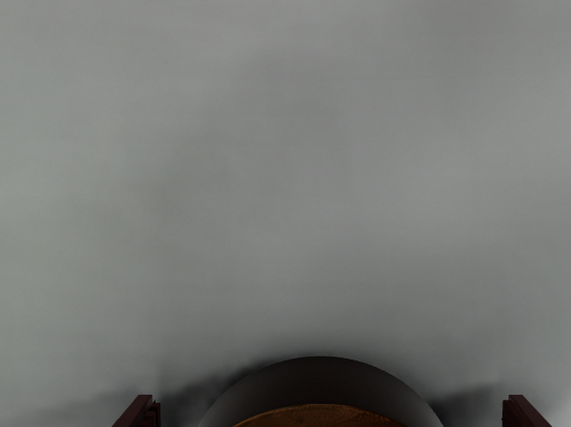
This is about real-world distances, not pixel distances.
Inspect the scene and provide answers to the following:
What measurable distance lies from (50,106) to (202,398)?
93 mm

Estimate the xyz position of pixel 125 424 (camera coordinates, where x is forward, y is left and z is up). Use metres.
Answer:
(0.120, 0.038, -0.051)

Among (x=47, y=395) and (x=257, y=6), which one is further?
(x=47, y=395)

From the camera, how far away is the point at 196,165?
0.433 feet

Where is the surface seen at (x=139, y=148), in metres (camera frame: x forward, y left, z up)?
(0.132, 0.040, 0.018)

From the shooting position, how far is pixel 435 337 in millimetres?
134

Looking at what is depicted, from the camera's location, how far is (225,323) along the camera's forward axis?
0.138m

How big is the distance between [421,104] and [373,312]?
0.060m

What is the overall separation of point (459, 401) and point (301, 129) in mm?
91

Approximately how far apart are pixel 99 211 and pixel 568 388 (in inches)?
5.64

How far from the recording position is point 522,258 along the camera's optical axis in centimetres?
12.9

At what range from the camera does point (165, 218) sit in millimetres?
135

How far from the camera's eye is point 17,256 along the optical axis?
0.458 ft

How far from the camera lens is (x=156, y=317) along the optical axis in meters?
0.139

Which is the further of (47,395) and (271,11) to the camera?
(47,395)

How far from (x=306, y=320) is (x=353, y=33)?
0.267 feet

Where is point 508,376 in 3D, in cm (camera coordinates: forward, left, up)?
(13.4, -6.5, -4.7)

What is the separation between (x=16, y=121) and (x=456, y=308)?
134 millimetres

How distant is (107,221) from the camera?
0.136 metres

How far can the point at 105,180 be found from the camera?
0.134m
